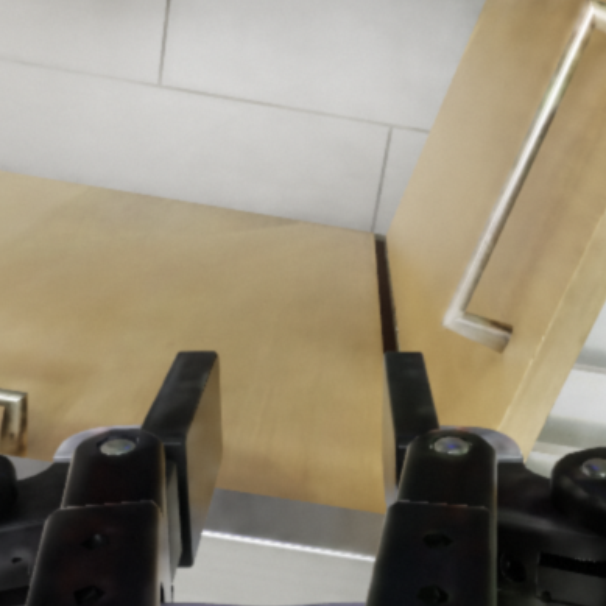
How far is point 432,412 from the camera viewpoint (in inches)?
5.54

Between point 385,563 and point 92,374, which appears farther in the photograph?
point 92,374

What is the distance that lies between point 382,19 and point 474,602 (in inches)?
45.35

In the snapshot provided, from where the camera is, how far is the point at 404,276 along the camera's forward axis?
0.870 m

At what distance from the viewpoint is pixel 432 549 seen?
9.3cm

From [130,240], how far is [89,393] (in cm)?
36.1

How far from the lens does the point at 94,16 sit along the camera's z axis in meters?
1.187

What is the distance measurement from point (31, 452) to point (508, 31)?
21.39 inches

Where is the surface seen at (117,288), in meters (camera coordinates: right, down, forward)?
(-0.153, -0.012, 0.784)

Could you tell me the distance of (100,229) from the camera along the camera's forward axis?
0.948m

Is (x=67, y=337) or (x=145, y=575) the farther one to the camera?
(x=67, y=337)

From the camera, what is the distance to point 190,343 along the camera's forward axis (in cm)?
69.2

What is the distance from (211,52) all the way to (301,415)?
716 mm

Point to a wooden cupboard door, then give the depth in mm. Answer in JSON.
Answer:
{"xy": [549, 64], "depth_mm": 607}

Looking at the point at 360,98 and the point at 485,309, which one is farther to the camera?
the point at 360,98

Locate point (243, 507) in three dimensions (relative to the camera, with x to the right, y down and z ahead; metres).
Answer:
(-0.027, 0.093, 0.431)

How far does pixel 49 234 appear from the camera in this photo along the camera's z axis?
2.966ft

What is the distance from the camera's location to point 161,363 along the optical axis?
0.649 meters
